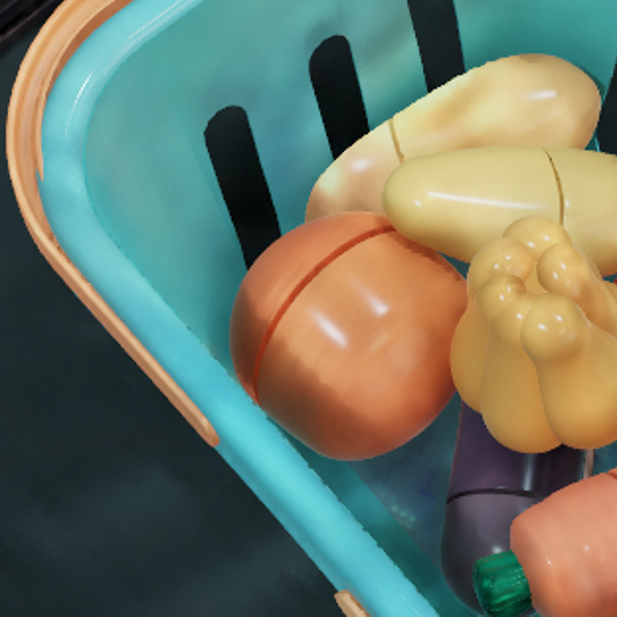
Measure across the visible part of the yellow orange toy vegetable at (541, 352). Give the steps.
Actual size ~ 4.4 cm
Edge pixels: (481, 413), (611, 283)
Size in pixels = sqrt((611 - 481)**2 + (413 - 283)**2) = 184 px
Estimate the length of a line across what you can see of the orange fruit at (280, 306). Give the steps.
Actual size ~ 4.8 cm
Edge pixels: (234, 369), (351, 211)
Size in pixels = sqrt((351 - 234)**2 + (369 - 211)**2) = 197 px
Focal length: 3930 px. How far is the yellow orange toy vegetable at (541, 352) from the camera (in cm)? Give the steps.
Depth = focal length * actual size / size in pixels = 3930 * 4.4 / 184 = 94.0 cm
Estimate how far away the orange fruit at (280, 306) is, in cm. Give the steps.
Depth = focal length * actual size / size in pixels = 3930 * 4.8 / 197 = 95.8 cm
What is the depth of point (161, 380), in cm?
87.7
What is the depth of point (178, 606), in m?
0.987
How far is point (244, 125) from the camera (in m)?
1.045
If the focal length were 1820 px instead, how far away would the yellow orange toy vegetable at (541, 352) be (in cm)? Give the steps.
Depth = focal length * actual size / size in pixels = 1820 * 4.4 / 184 = 43.5 cm
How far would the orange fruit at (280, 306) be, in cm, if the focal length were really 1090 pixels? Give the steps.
Depth = focal length * actual size / size in pixels = 1090 * 4.8 / 197 = 26.6 cm
